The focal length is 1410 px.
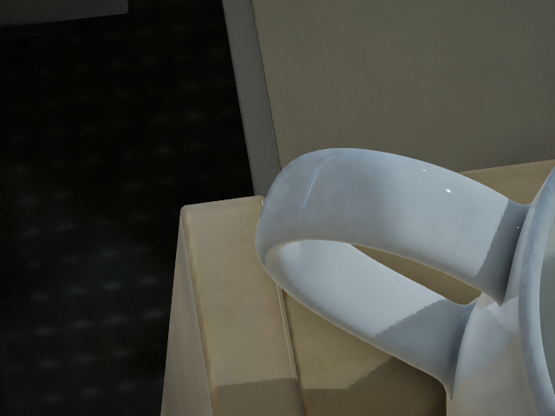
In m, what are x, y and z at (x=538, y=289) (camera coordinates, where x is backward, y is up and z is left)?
(-0.205, -0.012, -0.038)

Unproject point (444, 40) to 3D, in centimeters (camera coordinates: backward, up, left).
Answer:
(-37.0, 4.4, -4.4)

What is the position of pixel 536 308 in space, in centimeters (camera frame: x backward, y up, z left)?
(-20.4, -1.5, -3.8)

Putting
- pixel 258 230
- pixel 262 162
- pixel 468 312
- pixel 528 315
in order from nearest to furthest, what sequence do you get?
1. pixel 528 315
2. pixel 258 230
3. pixel 468 312
4. pixel 262 162

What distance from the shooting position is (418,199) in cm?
21.2

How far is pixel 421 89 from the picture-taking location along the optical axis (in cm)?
36.5

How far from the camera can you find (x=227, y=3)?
368 millimetres

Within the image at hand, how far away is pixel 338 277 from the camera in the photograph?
259 millimetres

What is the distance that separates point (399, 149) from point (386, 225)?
15.0 cm

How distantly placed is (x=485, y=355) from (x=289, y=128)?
0.137m

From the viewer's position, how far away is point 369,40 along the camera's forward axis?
1.207 feet

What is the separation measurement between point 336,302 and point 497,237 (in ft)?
0.168

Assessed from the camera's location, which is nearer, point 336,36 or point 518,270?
point 518,270

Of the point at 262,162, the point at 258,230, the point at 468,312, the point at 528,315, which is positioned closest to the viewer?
the point at 528,315

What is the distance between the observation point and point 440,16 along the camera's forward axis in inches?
14.64

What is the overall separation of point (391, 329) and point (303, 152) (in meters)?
0.096

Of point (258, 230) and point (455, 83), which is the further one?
point (455, 83)

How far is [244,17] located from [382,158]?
0.160 meters

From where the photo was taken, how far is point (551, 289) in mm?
300

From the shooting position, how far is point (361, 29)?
14.51 inches

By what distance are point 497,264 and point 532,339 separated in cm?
1.7

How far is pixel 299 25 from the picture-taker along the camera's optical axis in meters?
0.367
